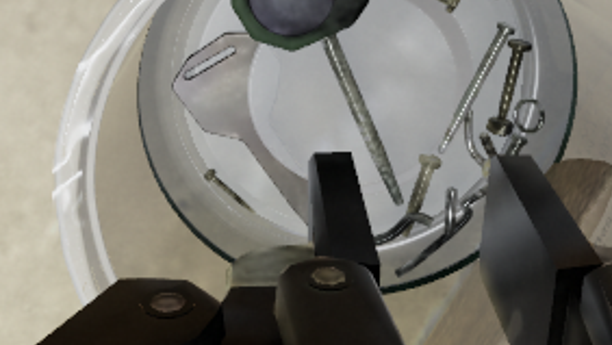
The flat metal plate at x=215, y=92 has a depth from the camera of two hundred fifty-one millimetres.
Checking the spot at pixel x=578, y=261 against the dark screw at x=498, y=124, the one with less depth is the spot at pixel x=578, y=261.
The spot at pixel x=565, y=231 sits one hundred forty-six millimetres from the camera.
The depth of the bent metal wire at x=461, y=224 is two hundred sixty-two millimetres.
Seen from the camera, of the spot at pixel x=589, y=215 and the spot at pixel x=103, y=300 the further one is the spot at pixel x=589, y=215.
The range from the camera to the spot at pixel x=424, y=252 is two hundred sixty-two millimetres.
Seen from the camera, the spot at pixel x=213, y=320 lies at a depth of one hundred twenty millimetres.
